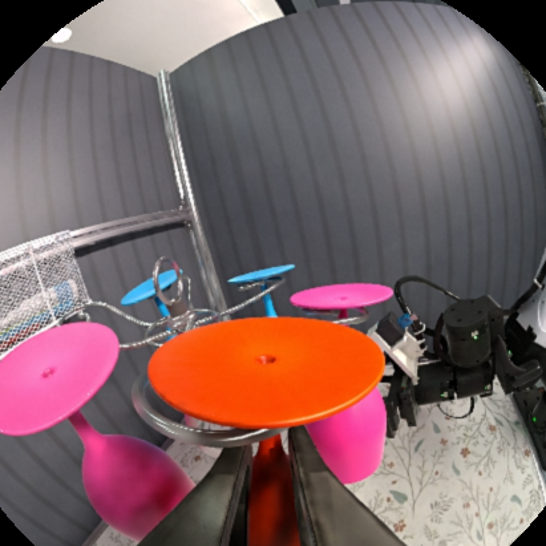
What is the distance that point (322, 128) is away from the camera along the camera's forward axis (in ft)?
1.474

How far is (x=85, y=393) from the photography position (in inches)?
2.00

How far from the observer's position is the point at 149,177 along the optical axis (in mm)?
496

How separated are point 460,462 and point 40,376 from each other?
48.4 cm

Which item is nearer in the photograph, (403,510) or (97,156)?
(403,510)

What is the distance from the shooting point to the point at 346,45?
0.355 m

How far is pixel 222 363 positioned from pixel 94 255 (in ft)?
1.417

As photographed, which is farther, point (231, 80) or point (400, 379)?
point (231, 80)

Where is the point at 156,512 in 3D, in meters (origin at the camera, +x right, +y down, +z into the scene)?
(-0.067, 0.131, 0.070)

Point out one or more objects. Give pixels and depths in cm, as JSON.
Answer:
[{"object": "blue wine glass", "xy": [130, 296], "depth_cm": 22.0}, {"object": "pink wine glass", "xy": [113, 464], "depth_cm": 7.2}, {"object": "metal wine glass rack", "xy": [182, 319], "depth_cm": 14.6}, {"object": "orange wine glass", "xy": [262, 351], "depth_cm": 8.0}]

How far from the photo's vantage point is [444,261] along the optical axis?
1.448 ft

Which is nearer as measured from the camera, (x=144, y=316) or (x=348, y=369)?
(x=348, y=369)

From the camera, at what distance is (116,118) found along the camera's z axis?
38.6 centimetres

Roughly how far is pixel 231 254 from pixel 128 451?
560mm

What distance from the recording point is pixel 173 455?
0.348 m

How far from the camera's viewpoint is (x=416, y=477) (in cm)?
20.9

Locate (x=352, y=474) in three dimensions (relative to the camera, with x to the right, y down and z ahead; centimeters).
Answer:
(6.9, 16.8, 13.8)

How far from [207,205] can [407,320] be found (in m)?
0.546
